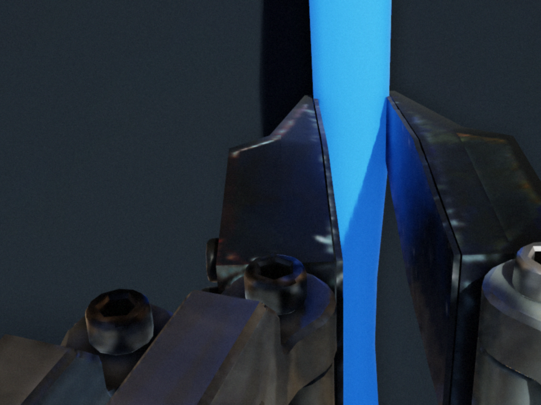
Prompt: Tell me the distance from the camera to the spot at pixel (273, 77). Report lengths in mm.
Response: 159

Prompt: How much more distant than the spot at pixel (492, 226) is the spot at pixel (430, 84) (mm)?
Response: 69

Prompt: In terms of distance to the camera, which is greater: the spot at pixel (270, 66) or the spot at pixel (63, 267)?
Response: spot at pixel (63, 267)

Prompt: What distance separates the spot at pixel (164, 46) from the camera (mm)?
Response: 163

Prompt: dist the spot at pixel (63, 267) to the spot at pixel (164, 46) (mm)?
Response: 67

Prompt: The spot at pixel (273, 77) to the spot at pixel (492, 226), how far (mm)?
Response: 85

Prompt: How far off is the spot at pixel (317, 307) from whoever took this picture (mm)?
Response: 69

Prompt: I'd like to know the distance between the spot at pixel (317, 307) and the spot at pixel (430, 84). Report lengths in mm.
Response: 90

